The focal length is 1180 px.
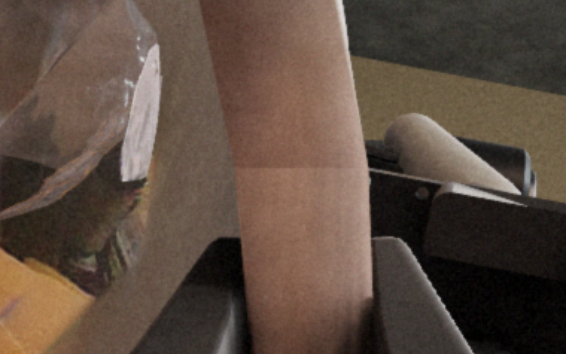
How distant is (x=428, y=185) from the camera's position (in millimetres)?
368

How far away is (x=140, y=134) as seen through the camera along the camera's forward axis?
1.512ft

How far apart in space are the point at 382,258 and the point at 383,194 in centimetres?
26.7

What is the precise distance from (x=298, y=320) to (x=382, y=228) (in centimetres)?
27.5

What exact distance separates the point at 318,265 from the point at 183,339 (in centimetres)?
1.4

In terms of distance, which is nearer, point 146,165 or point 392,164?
point 392,164

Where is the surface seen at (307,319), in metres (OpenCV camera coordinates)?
(0.002, 0.012, 0.098)

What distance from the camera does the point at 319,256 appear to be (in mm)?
97

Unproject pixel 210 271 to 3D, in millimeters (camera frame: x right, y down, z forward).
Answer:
(-6, 8, 103)

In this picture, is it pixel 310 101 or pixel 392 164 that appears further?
pixel 392 164

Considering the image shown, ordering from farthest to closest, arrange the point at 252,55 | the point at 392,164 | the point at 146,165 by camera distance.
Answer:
the point at 146,165
the point at 392,164
the point at 252,55

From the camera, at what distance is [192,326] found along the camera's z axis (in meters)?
0.092

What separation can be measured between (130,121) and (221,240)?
342 millimetres

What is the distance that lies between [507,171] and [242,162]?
0.417 m

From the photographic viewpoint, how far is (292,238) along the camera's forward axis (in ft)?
0.318

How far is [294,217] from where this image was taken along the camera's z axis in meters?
0.097

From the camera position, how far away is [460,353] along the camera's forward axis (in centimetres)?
8.7

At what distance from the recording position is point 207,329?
0.301 ft

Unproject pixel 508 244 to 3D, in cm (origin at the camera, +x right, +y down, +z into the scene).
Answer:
(6.6, 2.0, 34.5)

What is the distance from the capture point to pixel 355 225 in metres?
0.097

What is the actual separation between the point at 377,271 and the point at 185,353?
0.070ft

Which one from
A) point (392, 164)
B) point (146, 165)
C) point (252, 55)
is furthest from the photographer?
point (146, 165)

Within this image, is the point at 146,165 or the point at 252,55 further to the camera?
the point at 146,165
